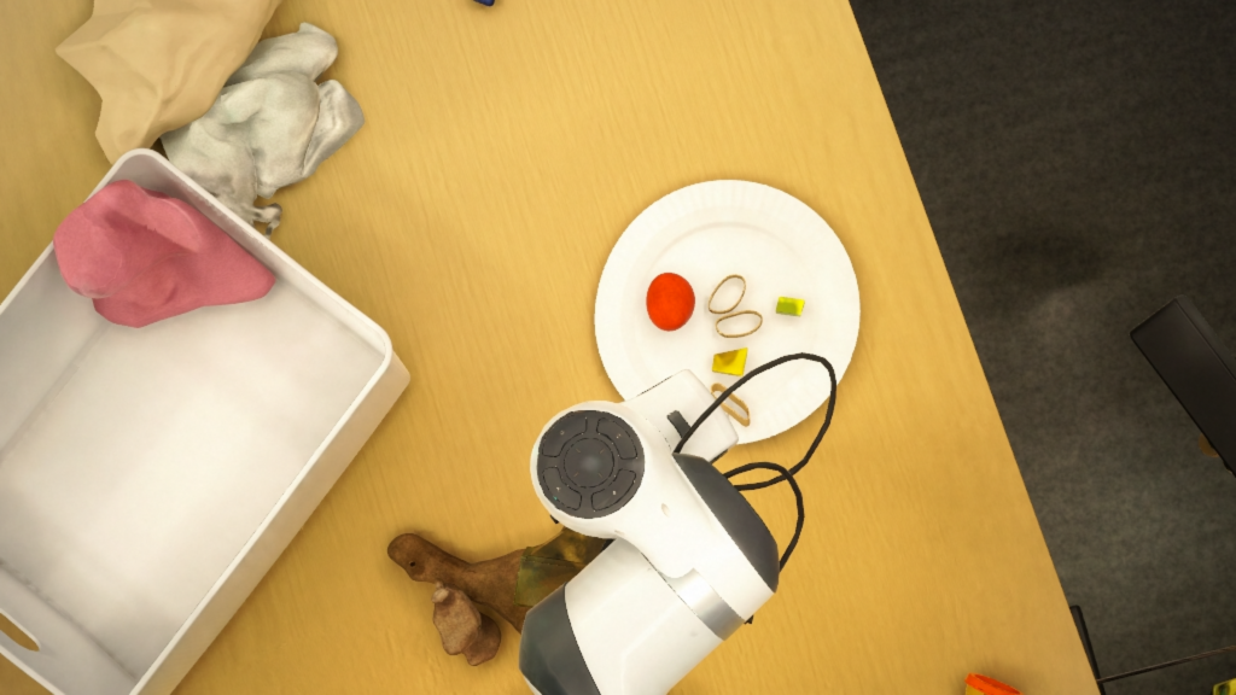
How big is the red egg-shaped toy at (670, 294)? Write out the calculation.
Actual span ≈ 5.1 cm
Edges: (670, 272), (670, 331)
Apparent span = 331 - 272 = 59 px
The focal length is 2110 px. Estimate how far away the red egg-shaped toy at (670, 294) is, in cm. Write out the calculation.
Depth = focal length · actual span / apparent span = 2110 · 5.1 / 59 = 182.4 cm
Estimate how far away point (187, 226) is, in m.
1.719
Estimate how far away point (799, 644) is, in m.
1.767
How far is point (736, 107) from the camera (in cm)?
183.8
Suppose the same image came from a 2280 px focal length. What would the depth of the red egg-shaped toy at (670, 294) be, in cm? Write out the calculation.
Depth = focal length · actual span / apparent span = 2280 · 5.1 / 59 = 197.1 cm
